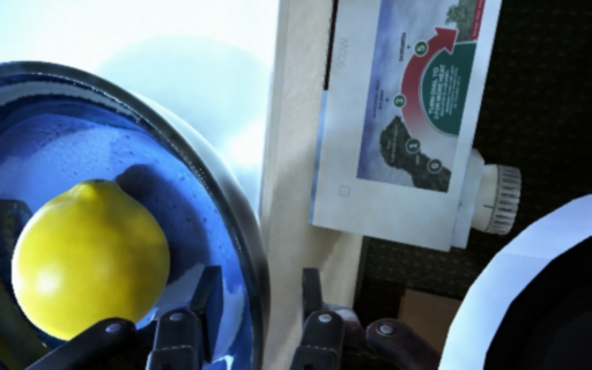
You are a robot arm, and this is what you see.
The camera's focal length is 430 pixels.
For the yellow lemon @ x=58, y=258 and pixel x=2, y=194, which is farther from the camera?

Between pixel x=2, y=194 and the yellow lemon @ x=58, y=258, the one that lies farther from the camera is pixel x=2, y=194.

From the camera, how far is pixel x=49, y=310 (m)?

From the viewpoint of this photo, pixel x=49, y=310 is 0.182m away.

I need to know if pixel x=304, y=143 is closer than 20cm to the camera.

No.

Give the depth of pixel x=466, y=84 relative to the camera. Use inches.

Measured from the camera, pixel x=466, y=84 is 13.1in away.

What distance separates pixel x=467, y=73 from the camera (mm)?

From where the picture was taken, pixel x=467, y=73 is about 330mm away.

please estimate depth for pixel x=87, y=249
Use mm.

In camera coordinates, pixel x=87, y=249 has a depth of 181mm.

